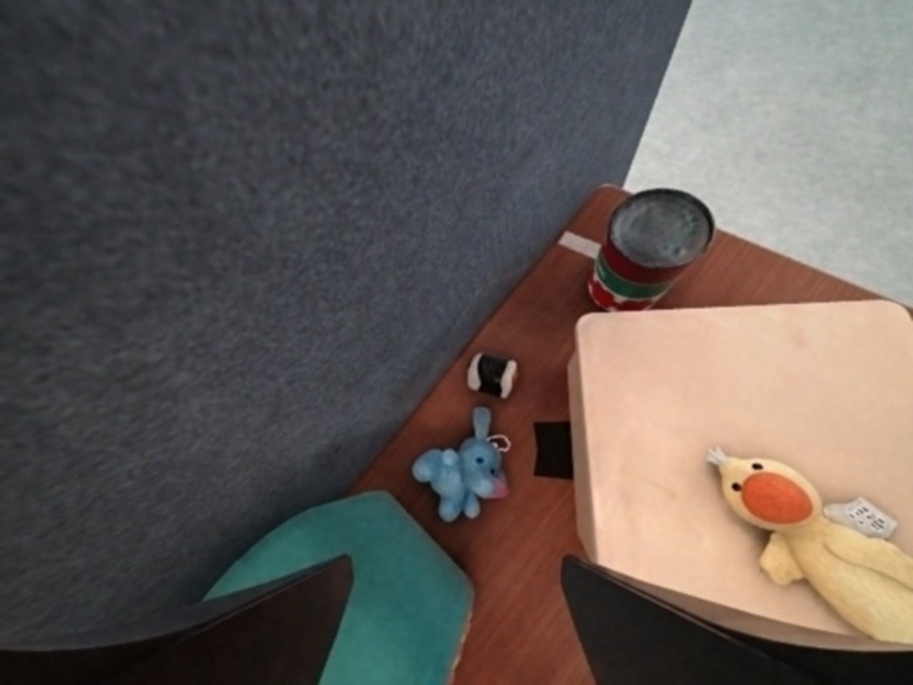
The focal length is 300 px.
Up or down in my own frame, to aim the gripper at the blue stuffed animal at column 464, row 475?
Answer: Down
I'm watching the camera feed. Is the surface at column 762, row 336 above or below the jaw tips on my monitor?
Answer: Above
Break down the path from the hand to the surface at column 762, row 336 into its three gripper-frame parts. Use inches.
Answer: 6.1 inches to the right, 2.4 inches up, 2.8 inches forward
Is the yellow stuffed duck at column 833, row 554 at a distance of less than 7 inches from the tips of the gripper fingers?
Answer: Yes
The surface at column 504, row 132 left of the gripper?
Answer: No
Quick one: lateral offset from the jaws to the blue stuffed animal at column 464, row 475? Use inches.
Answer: 0.2 inches to the right
